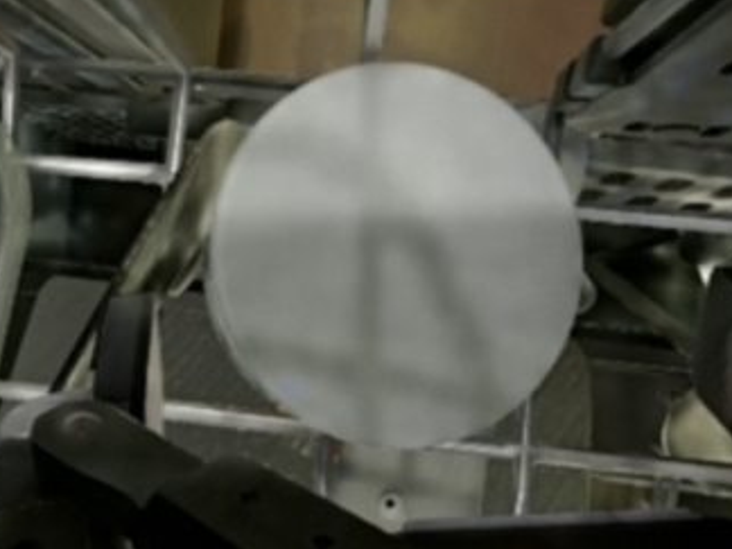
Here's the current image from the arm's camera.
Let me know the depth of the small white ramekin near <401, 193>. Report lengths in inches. 7.6 inches
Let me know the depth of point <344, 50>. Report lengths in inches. 32.3 inches
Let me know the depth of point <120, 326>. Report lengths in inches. 5.4 inches
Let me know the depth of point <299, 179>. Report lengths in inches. 7.4 inches
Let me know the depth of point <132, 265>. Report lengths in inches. 7.6 inches
